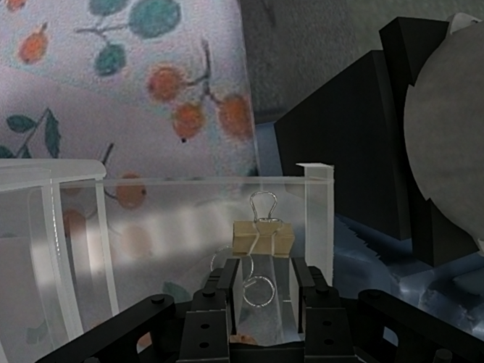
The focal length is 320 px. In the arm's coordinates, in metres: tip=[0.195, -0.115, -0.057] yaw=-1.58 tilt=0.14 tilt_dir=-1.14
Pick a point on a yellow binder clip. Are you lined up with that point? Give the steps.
Yellow binder clip: at (253, 239)
Spot straight below the gripper: (257, 258)
Gap right in the image: about -0.003 m
Gap up in the image: about 0.016 m
Image right, in the arm's axes = (cos(yaw), sin(yaw)) = (cos(-1.58), sin(-1.58)) = (-0.009, -1.000)
Image up, in the arm's axes = (-sin(yaw), cos(yaw)) = (1.000, -0.009)
Move = gap right * image right + gap up * image up = -0.003 * (-0.009, -1.000) + 0.016 * (1.000, -0.009) = (0.016, 0.003) m
Goal = tip + move = (0.195, -0.115) + (0.016, 0.003) = (0.211, -0.112) m
Distance to move = sqrt(0.016^2 + 0.003^2) = 0.016 m
Lined up (within 0.02 m)? 0.016 < 0.02, so yes
